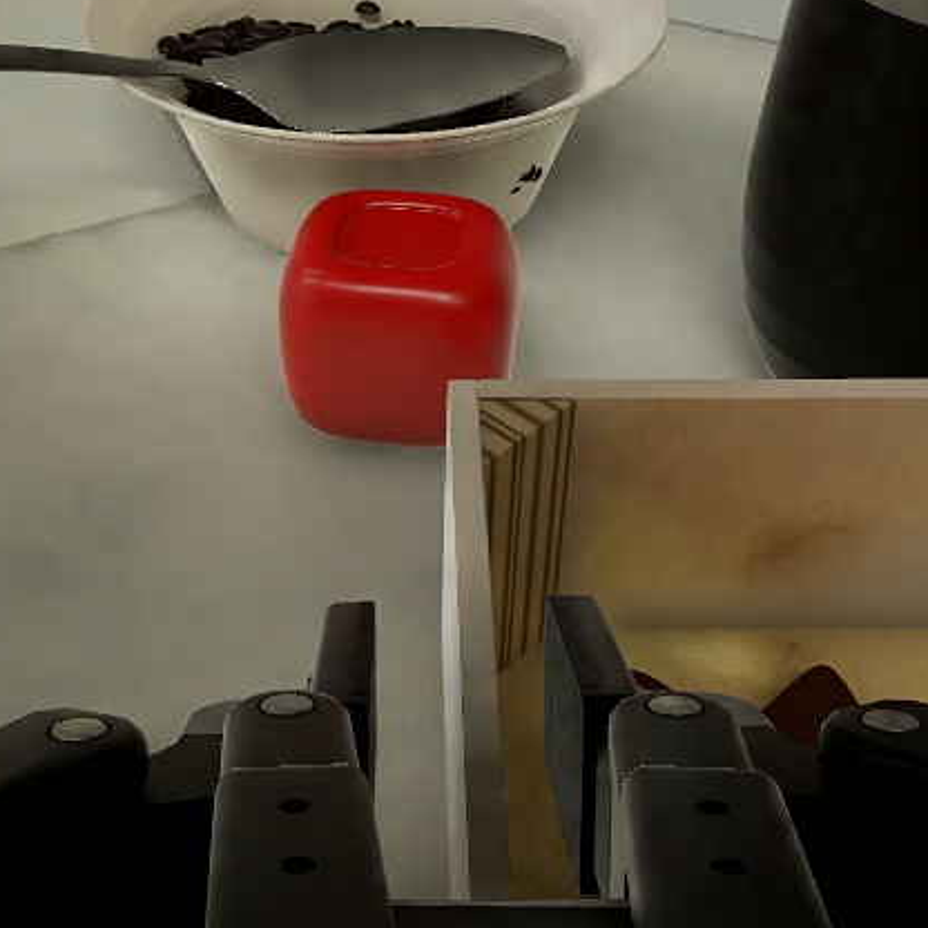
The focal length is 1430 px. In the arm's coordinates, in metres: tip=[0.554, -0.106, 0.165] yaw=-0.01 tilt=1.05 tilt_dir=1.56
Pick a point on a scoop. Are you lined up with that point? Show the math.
Scoop: pixel (342, 88)
Where the gripper would land, going straight down: below the picture
Error right in the picture ≈ -0.022 m
Error up in the picture ≈ 0.233 m
Picture right, in the arm's axes = (cos(yaw), sin(yaw)) = (cos(-0.01), sin(-0.01)) = (1.000, -0.010)
Picture up, in the arm's axes = (-sin(yaw), cos(yaw)) = (0.010, 1.000)
Move = error right × picture right + error up × picture up = -0.022 × (1.000, -0.010) + 0.233 × (0.010, 1.000) = (-0.020, 0.233) m
Target = tip + move = (0.554, -0.106) + (-0.020, 0.233) = (0.534, 0.127) m
Distance to move = √((-0.020)² + 0.233²) = 0.234 m
Lined up (within 0.02 m)? 0.234 ≥ 0.02, so no
